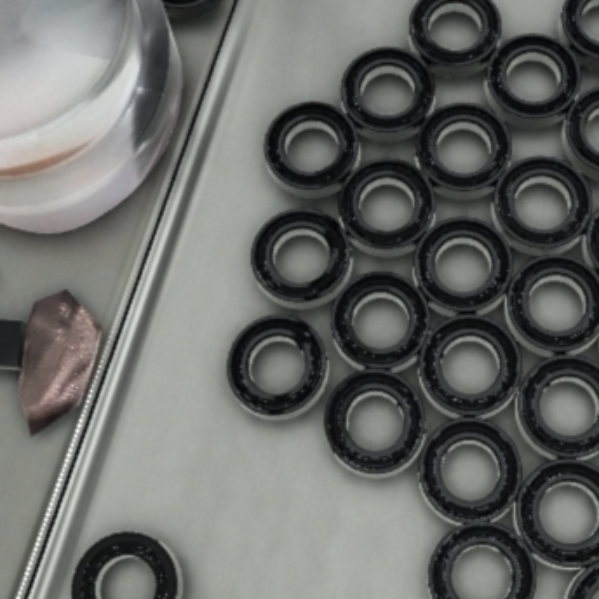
The point at (411, 432) — depth? A rough figure will do.
Answer: It's about 88cm away.
The point at (554, 129) — depth? A rough figure will do.
Answer: It's about 95cm away.
The point at (296, 471) — depth? A rough figure will do.
Answer: It's about 90cm away.
The point at (444, 216) — depth? A rough figure will do.
Answer: It's about 94cm away.
The point at (396, 559) — depth? A rough figure will do.
Answer: It's about 88cm away.
The point at (371, 91) — depth? A rough figure will do.
Answer: It's about 97cm away.
what depth is the point at (4, 302) at
A rough figure will do.
Answer: Maybe 95cm.
Please estimate how far the point at (296, 471) lies from the point at (396, 559). A rough figure will do.
Answer: About 9cm.
